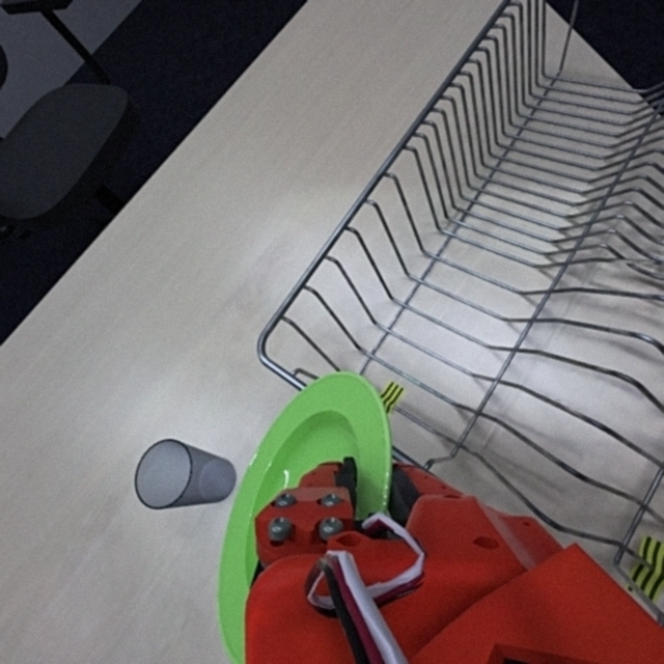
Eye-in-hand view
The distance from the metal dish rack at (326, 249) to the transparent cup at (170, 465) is 7.9 inches.
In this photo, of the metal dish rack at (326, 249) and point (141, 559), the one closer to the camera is the metal dish rack at (326, 249).
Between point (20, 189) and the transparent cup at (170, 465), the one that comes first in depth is the transparent cup at (170, 465).
